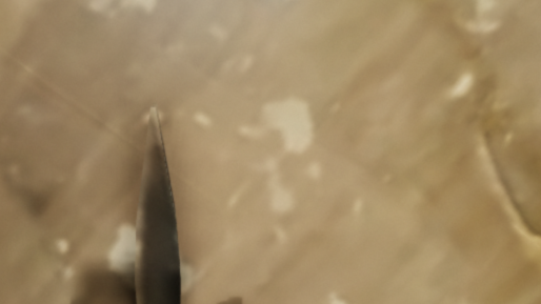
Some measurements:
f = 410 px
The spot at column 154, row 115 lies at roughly nine centimetres from the camera.
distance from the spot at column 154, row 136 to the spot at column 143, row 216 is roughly two centimetres
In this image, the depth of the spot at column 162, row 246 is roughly nine centimetres.
